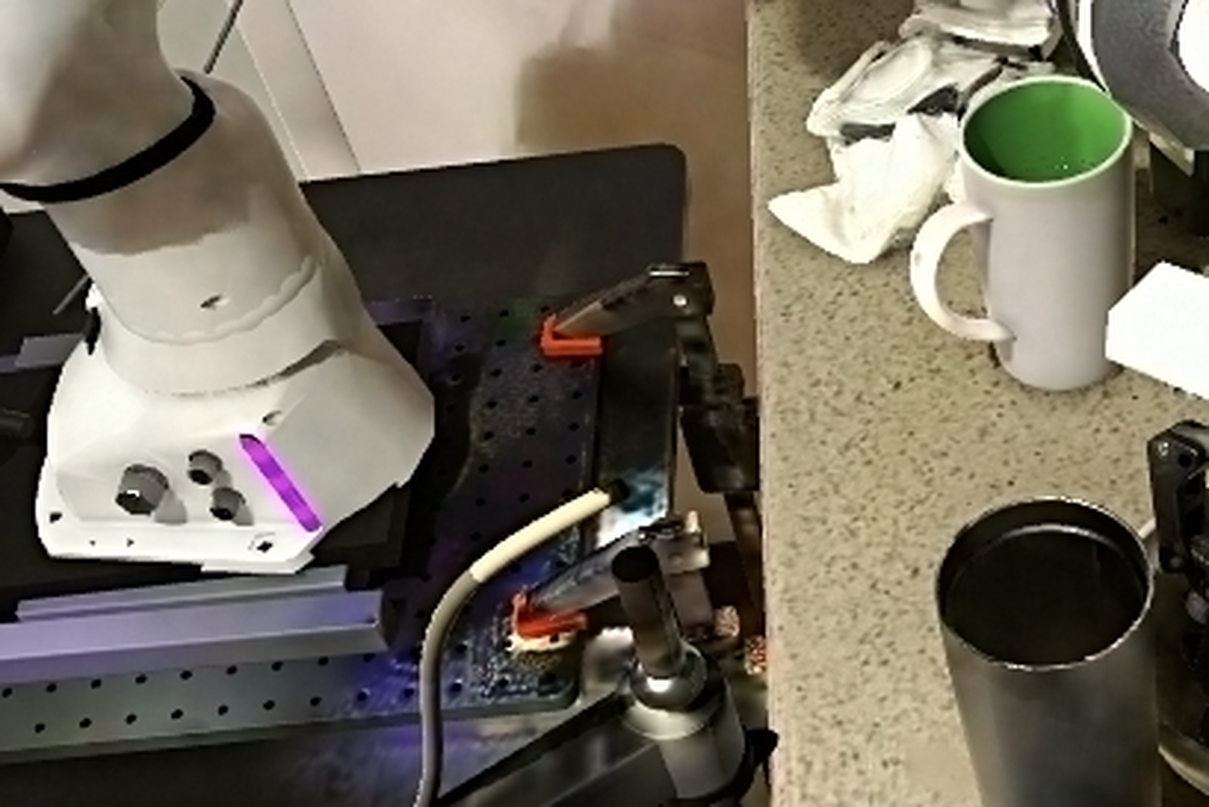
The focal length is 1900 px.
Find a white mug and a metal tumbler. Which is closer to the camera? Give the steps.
White mug: pixel (1015, 211), depth: about 90.9 cm
Metal tumbler: pixel (1086, 663), depth: about 66.4 cm
Depths: 66.4 < 90.9
Closer to the camera: metal tumbler
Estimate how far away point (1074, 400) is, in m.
1.006
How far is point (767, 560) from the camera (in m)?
0.970
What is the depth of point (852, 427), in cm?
101.5
